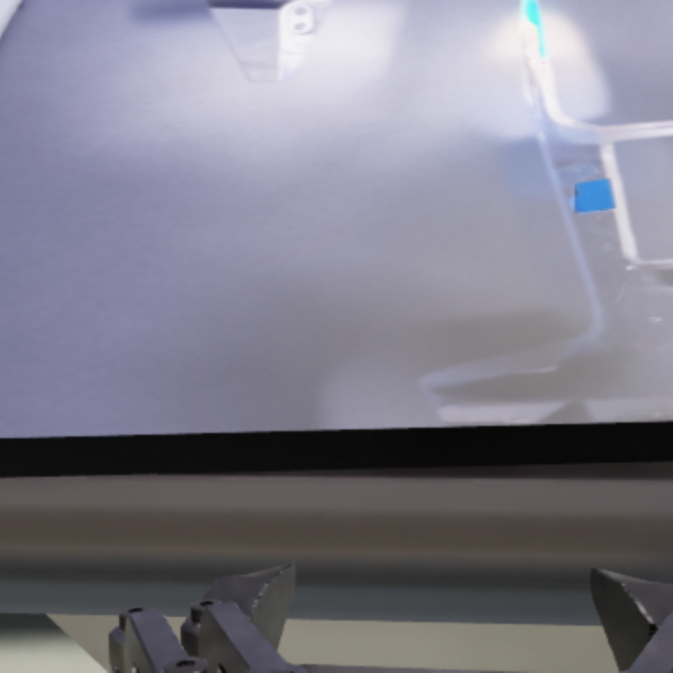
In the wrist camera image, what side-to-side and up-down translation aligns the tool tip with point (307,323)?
4.2 cm to the left, then 6.8 cm up

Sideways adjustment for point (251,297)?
6.2 cm to the left

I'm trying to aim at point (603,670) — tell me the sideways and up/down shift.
10.2 cm to the right, then 14.2 cm down

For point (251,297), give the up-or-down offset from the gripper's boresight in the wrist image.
7.7 cm up

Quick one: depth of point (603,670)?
50.6 cm

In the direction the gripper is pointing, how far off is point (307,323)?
4.0 cm

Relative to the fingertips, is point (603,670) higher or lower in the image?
lower

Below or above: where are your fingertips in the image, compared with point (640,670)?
above

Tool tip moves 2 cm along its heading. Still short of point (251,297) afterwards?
yes

